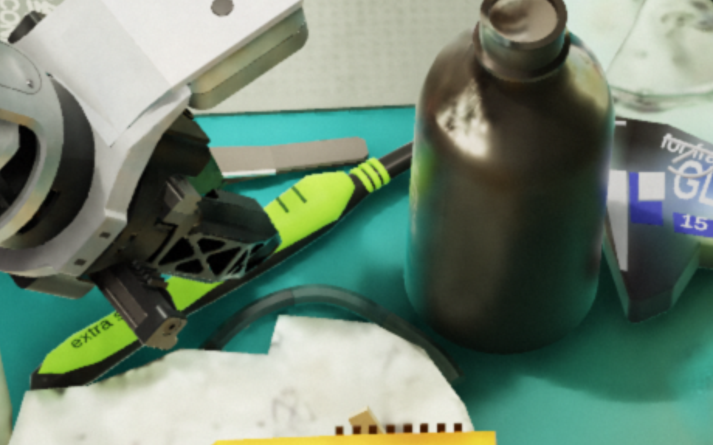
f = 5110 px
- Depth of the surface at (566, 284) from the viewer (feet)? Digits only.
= 5.0
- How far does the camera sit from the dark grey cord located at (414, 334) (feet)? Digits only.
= 5.0
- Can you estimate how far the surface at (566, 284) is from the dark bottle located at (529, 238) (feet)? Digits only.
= 0.1
